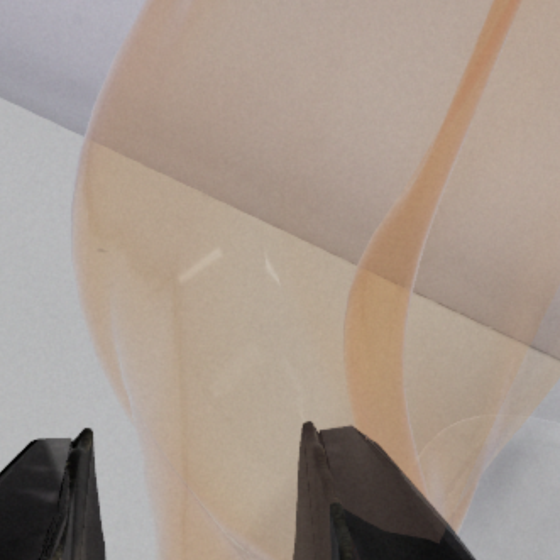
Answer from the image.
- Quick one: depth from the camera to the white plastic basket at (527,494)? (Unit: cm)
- 43.4 centimetres.
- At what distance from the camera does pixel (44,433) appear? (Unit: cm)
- 53.5 centimetres.
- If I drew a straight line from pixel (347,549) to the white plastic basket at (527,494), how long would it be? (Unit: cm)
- 37.2 centimetres.
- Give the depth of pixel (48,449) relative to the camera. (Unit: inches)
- 3.6 inches.
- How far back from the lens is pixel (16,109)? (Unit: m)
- 0.749 metres.
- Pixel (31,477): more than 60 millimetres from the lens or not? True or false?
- True.
